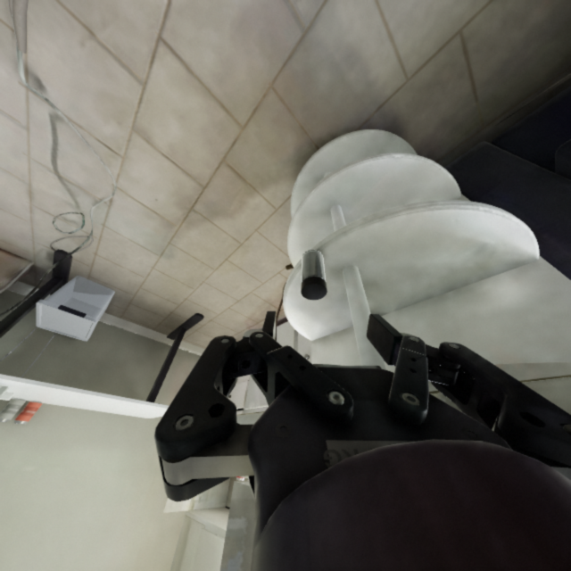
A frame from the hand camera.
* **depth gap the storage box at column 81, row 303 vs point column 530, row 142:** 745 millimetres
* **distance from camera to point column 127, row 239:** 1146 millimetres
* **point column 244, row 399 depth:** 1478 millimetres
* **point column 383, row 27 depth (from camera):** 538 millimetres
